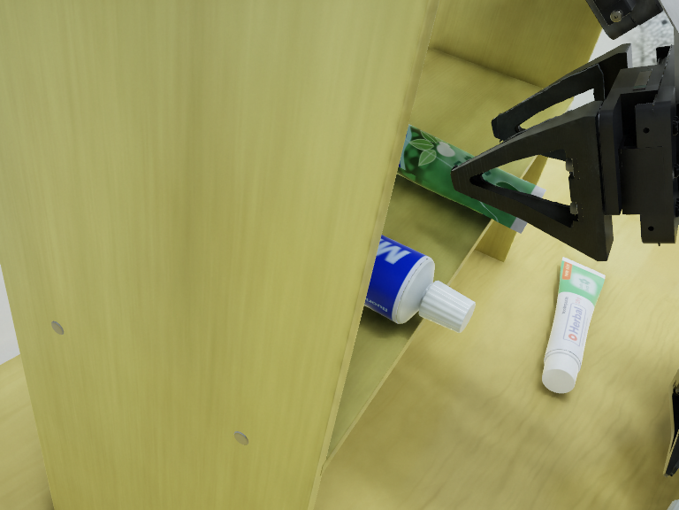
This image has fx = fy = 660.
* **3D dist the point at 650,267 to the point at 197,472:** 55.2 centimeters
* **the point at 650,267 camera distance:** 67.0 centimeters
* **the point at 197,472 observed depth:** 27.1 centimeters
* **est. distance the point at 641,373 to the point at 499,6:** 32.1 centimeters
